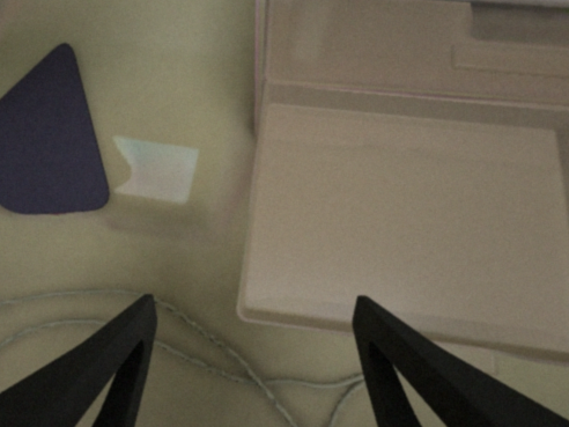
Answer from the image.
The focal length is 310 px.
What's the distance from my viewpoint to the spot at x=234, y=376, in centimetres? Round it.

Looks like 20 cm.

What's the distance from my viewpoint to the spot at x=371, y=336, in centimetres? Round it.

Looks like 10 cm.

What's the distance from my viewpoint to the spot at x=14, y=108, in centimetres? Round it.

Looks like 22 cm.

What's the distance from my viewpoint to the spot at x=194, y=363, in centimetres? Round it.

Looks like 20 cm.

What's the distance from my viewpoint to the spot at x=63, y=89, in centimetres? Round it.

Looks like 23 cm.

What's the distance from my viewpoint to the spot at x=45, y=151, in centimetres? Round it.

Looks like 21 cm.

